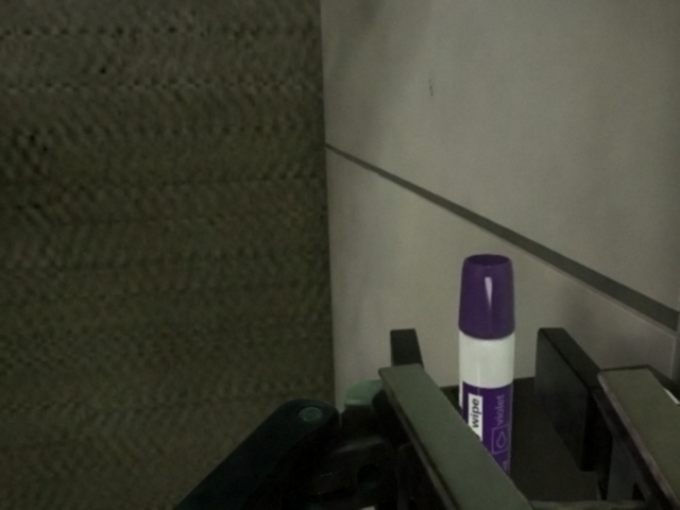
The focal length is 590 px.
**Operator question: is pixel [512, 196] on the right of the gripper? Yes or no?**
Yes

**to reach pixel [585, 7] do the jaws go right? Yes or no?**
Yes

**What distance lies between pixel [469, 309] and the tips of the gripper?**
2 centimeters

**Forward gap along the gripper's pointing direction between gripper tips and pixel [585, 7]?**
11 centimeters

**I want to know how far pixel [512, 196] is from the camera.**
32 centimeters

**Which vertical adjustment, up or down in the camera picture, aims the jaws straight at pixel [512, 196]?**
Up

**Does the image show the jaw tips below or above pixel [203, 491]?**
Above

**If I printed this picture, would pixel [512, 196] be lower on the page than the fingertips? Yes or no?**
No

